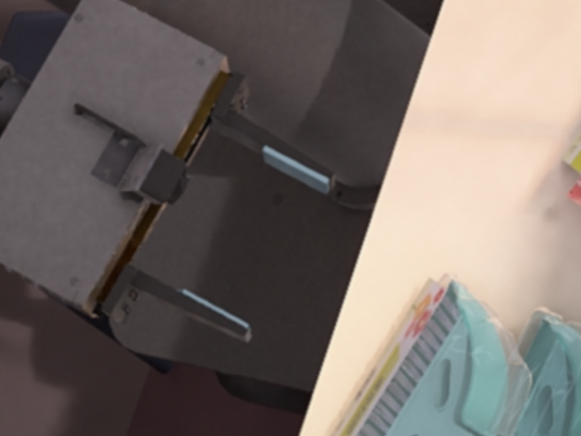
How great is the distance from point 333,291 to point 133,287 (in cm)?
63.9

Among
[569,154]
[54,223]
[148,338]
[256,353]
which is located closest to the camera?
[54,223]

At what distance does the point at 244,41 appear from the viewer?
1275 mm

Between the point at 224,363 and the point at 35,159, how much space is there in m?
0.708

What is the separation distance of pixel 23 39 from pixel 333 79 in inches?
27.20

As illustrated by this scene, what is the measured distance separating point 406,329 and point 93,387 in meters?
1.431

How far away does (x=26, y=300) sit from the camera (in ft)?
8.165

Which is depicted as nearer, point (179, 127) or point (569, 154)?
point (179, 127)

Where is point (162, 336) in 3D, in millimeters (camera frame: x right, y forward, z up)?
(-127, 1591, -117)

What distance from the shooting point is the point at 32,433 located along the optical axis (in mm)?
2356

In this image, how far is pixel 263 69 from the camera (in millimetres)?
1302

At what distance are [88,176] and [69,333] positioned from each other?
5.194ft

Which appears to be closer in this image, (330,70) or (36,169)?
(36,169)

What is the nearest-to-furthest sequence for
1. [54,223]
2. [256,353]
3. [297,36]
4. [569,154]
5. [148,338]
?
[54,223]
[569,154]
[297,36]
[256,353]
[148,338]

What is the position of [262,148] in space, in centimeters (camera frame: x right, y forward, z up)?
(-1.5, 85.2, 3.7)

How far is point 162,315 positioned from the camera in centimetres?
160.3

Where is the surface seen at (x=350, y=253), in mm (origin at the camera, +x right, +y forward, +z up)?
(54, 1465, -32)

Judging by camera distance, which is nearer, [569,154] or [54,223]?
[54,223]

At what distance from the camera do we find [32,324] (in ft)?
8.056

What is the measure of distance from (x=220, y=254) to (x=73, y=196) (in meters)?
0.753

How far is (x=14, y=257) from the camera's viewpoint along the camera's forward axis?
2.708ft

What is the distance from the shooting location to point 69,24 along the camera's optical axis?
2.781 feet

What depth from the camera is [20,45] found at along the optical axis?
192.2 cm
